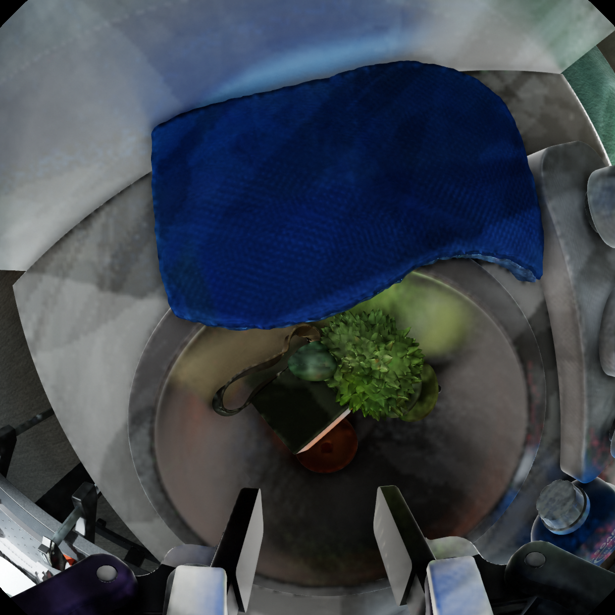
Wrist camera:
depth to the brown wavy strip at (312,334)	12.4 cm
measured depth of the point at (111,278)	8.1 cm
viewer distance to the point at (431,197)	6.5 cm
distance from camera to the point at (178,228)	6.4 cm
the point at (449,346) camera distance	11.6 cm
